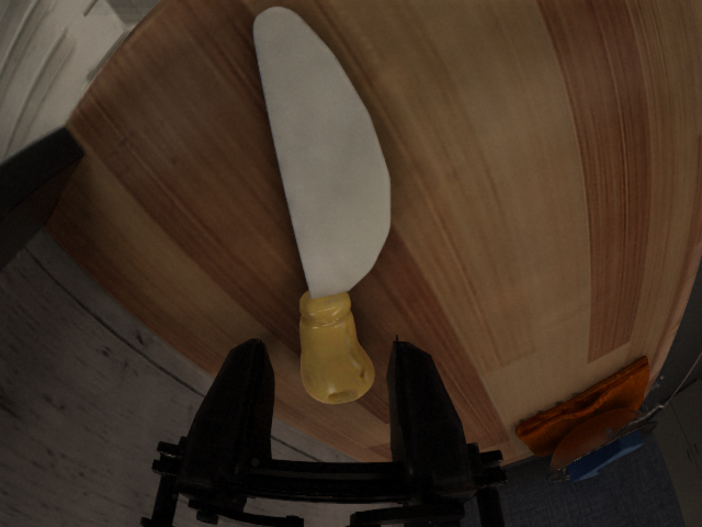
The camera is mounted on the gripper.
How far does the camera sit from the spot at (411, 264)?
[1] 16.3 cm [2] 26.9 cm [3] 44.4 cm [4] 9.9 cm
4
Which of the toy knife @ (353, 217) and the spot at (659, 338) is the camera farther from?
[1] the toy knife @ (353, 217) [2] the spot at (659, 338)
2
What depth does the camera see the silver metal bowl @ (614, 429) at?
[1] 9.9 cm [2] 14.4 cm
2
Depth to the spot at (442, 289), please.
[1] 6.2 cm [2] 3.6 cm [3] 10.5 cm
3
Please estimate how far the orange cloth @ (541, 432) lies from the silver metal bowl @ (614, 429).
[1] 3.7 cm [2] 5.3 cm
2
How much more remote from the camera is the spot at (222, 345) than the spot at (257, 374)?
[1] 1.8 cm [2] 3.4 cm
2
